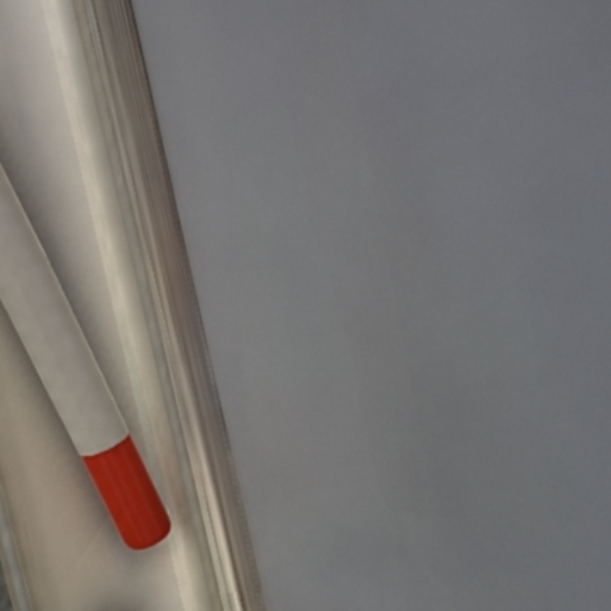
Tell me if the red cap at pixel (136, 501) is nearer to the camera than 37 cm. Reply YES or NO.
YES

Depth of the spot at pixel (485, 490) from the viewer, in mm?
That's 143 mm.

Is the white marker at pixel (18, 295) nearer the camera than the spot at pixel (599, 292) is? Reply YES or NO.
NO

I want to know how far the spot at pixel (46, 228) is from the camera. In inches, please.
Roughly 9 in.

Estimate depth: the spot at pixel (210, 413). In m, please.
Approximately 0.22 m.

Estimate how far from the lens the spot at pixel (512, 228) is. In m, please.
The spot at pixel (512, 228) sits about 0.13 m away.

